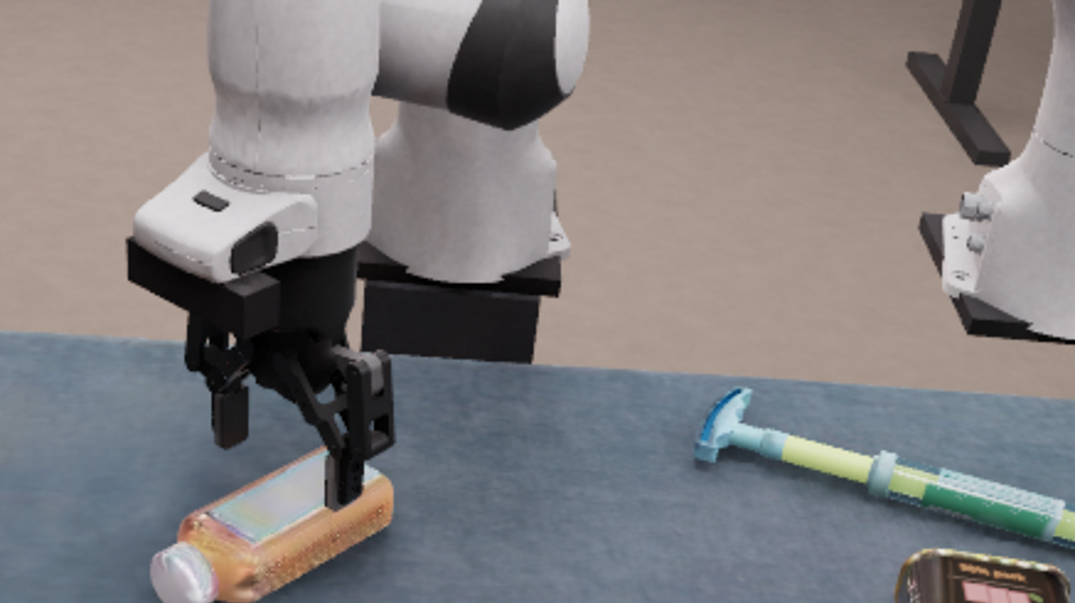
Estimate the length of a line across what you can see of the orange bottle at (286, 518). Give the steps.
Actual span: about 6.6 cm
Edge pixels: (264, 475), (312, 568)
Apparent span = sqrt((312 - 264)^2 + (568 - 475)^2) = 105 px
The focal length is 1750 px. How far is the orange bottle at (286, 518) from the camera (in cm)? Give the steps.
Depth = focal length * actual span / apparent span = 1750 * 6.6 / 105 = 110.0 cm
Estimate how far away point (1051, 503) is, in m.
1.140
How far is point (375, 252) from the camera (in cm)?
139.9
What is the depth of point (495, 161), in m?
1.342
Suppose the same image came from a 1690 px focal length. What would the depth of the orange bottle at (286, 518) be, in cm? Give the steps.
Depth = focal length * actual span / apparent span = 1690 * 6.6 / 105 = 106.2 cm
